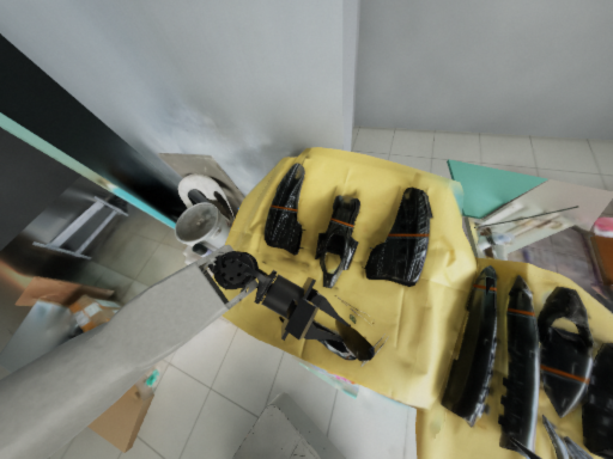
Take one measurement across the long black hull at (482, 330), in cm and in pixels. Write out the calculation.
True size ≈ 30.9 cm
Edge pixels: (460, 416), (496, 279)
Size in pixels = sqrt((496 - 460)^2 + (416 - 279)^2) = 142 px
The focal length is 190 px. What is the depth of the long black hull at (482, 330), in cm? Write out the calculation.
Distance from the camera = focal length * true size / size in pixels = 190 * 30.9 / 142 = 41.3 cm
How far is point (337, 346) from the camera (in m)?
0.438
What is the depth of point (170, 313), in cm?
25.1
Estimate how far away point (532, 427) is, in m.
0.354
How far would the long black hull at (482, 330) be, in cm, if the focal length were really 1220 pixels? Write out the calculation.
Distance from the camera = focal length * true size / size in pixels = 1220 * 30.9 / 142 = 265.5 cm
